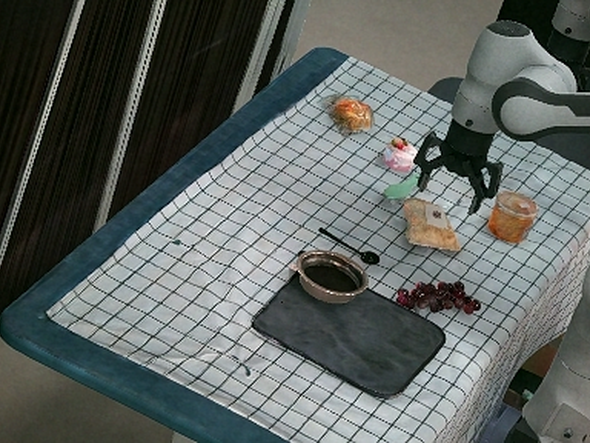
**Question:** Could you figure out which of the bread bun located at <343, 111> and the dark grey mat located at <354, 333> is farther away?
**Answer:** bread bun

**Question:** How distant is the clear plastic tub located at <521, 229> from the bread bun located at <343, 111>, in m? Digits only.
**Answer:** 0.46

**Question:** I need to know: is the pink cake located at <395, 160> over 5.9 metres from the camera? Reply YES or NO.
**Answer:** NO

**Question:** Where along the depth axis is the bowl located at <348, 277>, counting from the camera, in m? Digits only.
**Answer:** 3.91

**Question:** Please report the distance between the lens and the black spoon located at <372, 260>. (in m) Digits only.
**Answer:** 4.01

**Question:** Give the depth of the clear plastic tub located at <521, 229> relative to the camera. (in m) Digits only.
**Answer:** 4.20

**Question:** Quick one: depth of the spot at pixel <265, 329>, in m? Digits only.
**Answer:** 3.72

